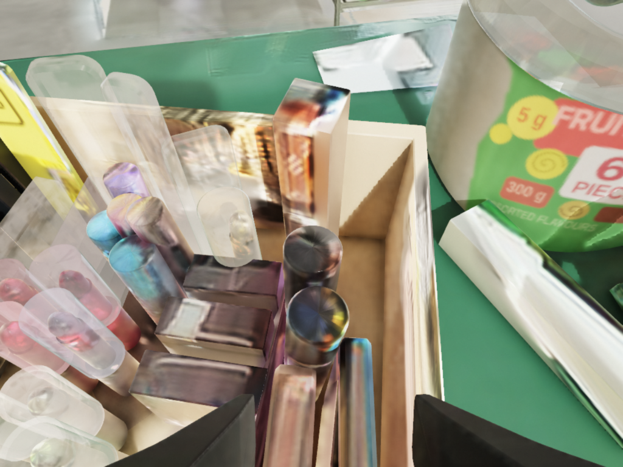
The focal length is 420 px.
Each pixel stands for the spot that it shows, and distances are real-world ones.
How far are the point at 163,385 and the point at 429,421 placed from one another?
0.12m

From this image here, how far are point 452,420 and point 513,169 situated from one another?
0.20 m

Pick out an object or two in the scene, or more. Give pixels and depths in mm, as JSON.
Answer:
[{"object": "dark-capped tube", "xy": [326, 321], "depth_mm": 120}, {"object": "long white slab", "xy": [575, 340], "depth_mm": 200}, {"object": "amber perfume box", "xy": [322, 144], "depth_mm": 147}]

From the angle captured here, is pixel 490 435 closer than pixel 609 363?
Yes

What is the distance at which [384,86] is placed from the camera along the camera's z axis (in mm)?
350

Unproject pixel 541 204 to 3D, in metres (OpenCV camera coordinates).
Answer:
(0.127, -0.016, 0.230)

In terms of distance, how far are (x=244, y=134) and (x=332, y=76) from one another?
0.623 ft

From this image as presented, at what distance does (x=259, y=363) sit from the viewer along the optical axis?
0.579 ft

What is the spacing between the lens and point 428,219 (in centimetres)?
16.2

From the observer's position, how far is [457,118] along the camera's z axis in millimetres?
254

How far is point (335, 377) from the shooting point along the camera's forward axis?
145 millimetres

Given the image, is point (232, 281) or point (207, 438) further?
point (232, 281)

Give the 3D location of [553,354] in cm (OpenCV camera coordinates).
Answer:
(12.4, 6.2, 21.2)

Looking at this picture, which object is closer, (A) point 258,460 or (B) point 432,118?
(A) point 258,460

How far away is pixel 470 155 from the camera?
0.25m

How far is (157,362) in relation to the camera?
0.16 metres

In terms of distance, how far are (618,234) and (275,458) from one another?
238 mm

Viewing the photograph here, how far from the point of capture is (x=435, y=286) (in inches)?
5.74
